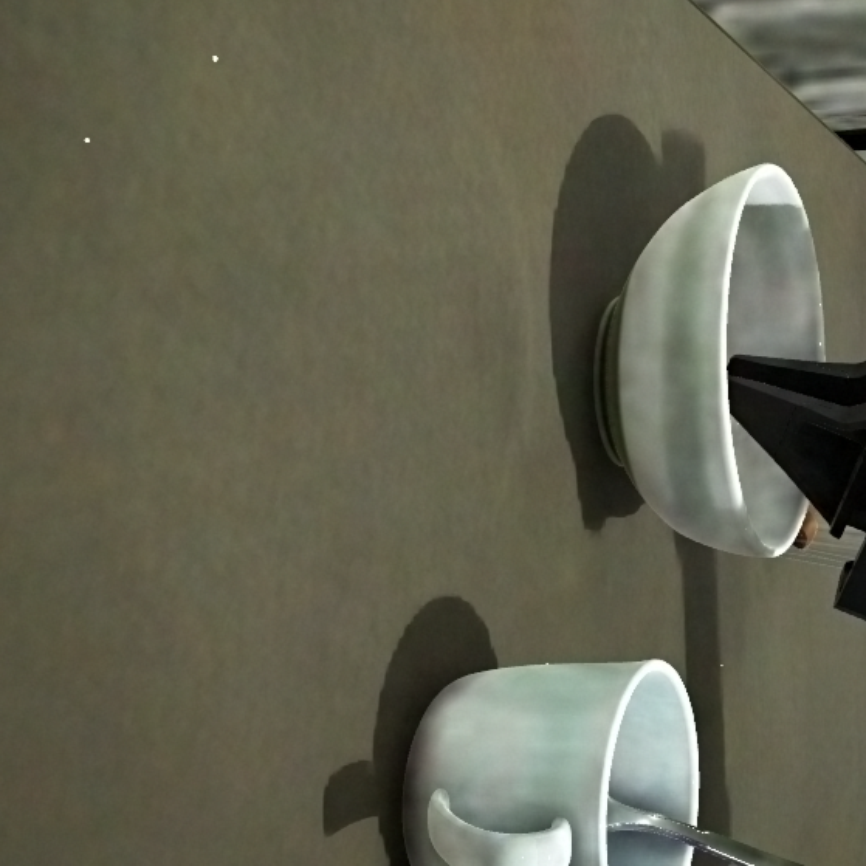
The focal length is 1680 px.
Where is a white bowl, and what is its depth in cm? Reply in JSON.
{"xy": [696, 287], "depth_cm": 64.1}
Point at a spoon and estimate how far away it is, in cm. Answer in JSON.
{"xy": [750, 854], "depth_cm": 58.2}
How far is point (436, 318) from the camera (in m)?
0.566
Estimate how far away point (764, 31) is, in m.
1.468
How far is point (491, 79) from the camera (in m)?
0.611
